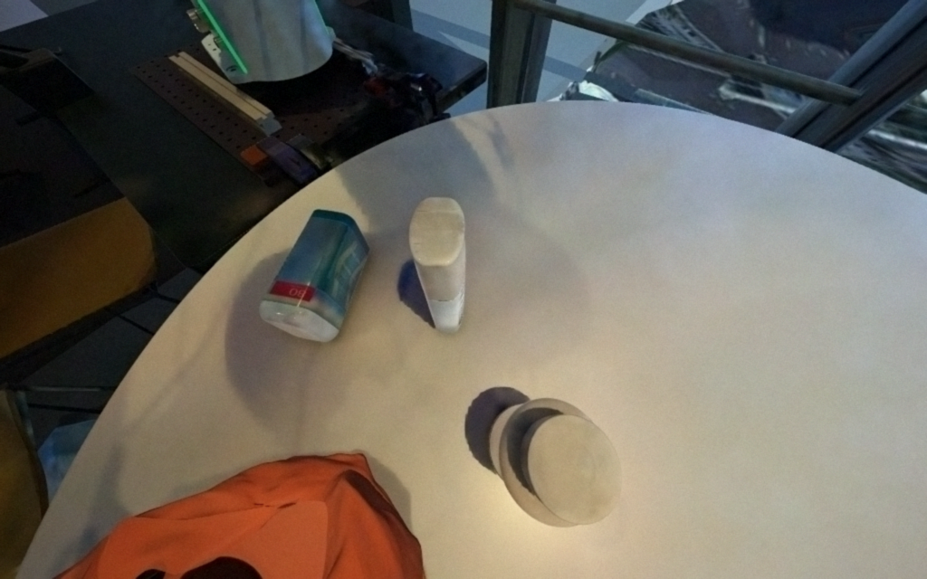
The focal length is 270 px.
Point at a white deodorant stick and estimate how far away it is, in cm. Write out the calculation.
Location: (443, 319)
Edge pixels: (430, 313), (464, 302)
Size in the image = sqrt((464 - 430)**2 + (313 - 302)**2) = 36 px
Physical size ~ 2.7 cm
Distance = focal length * physical size / size in the image = 270 * 2.7 / 36 = 20.2 cm
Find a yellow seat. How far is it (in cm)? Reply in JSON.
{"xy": [104, 273], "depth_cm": 68.2}
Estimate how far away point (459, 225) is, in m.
0.142
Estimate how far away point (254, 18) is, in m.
0.346
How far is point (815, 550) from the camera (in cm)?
17.6
